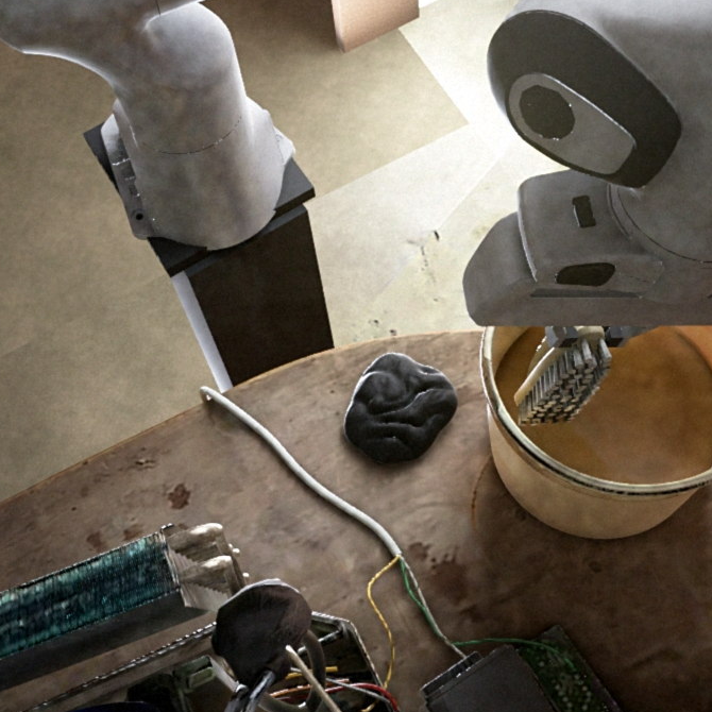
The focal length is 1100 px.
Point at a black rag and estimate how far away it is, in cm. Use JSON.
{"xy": [375, 417], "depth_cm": 97.4}
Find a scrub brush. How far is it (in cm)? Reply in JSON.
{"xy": [549, 377], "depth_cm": 77.7}
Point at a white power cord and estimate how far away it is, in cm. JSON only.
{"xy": [387, 539], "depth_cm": 94.3}
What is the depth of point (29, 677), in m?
0.858
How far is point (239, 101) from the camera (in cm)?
97.6
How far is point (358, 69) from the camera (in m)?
2.173
